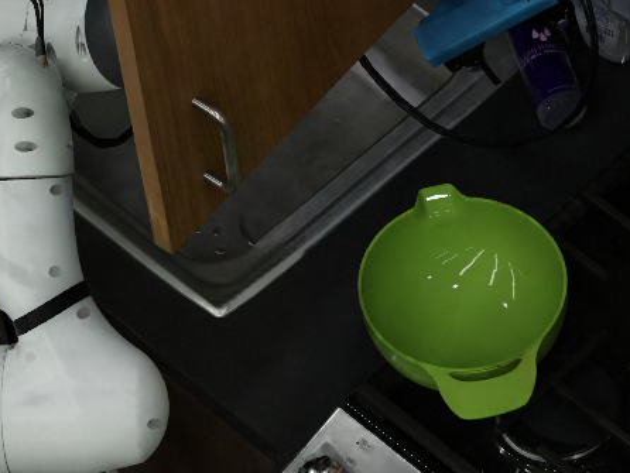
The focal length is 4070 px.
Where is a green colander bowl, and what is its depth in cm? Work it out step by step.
Location: (502, 305)
Edge pixels: (380, 231), (546, 355)
Apparent size = √((546 − 380)² + (355 − 231)²) = 207 px
Real size ≈ 19.5 cm
Depth = focal length × real size ÷ apparent size = 4070 × 19.5 ÷ 207 = 383.4 cm
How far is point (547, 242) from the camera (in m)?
3.632
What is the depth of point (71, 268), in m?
3.339
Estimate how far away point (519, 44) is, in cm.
394.8
